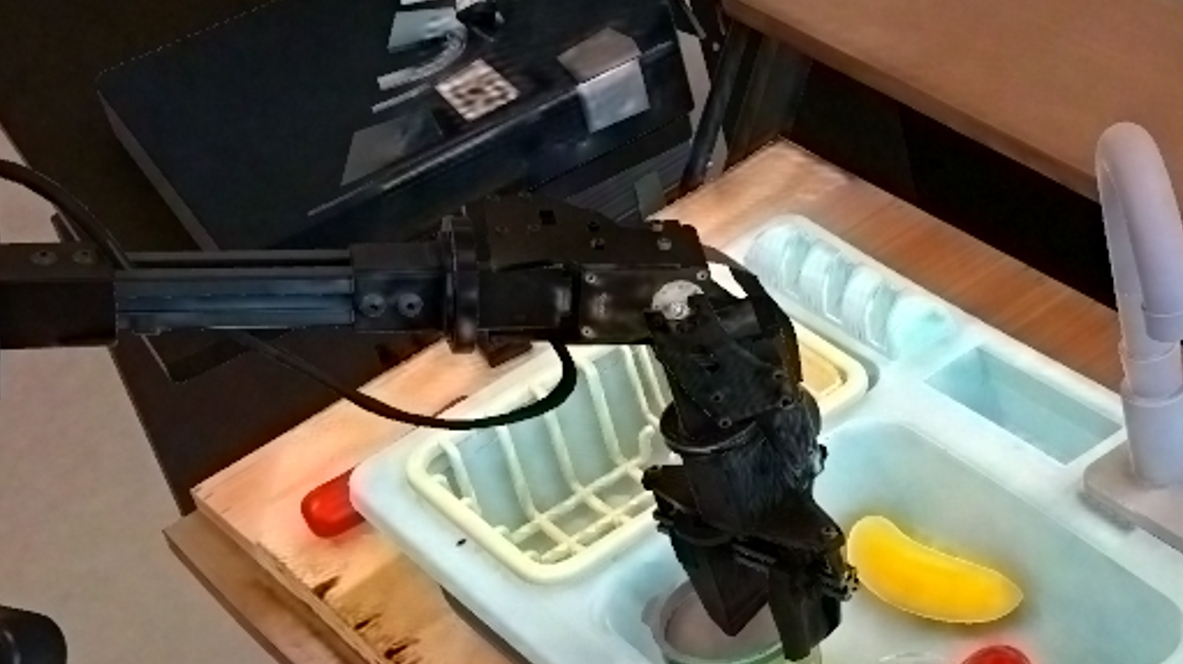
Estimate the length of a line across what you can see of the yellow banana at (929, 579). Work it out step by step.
Real span ≈ 2.8 cm
Endpoints: (913, 613), (942, 553)
Span in the image = √((942 − 913)² + (613 − 553)²) = 67 px
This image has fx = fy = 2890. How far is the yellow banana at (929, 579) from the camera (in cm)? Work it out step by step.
Depth = focal length × real span / span in the image = 2890 × 2.8 / 67 = 120.8 cm
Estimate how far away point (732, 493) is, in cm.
108.3
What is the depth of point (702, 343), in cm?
103.2
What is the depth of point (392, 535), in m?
1.27
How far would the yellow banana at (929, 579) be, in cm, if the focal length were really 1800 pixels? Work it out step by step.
Depth = focal length × real span / span in the image = 1800 × 2.8 / 67 = 75.2 cm
